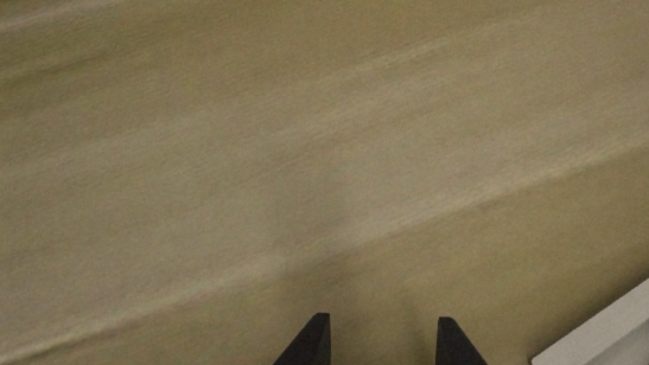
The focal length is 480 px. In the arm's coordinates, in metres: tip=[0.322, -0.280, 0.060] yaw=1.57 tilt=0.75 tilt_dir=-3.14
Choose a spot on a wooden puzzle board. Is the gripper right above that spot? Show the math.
Wooden puzzle board: at (567, 364)
Spot straight below the gripper: (384, 331)
Offset right in the picture ≈ 0.057 m
Offset up in the picture ≈ -0.007 m
Picture right, in the arm's axes = (cos(yaw), sin(yaw)) = (cos(1.57), sin(1.57)) = (0.001, 1.000)
Picture up, in the arm's axes = (-sin(yaw), cos(yaw)) = (-1.000, 0.001)
Move = offset right × picture right + offset up × picture up = 0.057 × (0.001, 1.000) + (-0.007) × (-1.000, 0.001) = (0.007, 0.057) m
Target = tip + move = (0.322, -0.280) + (0.007, 0.057) = (0.329, -0.223) m
Length of the move = √(0.007² + 0.057²) = 0.057 m
Lined up (within 0.02 m)? 0.057 ≥ 0.02, so no
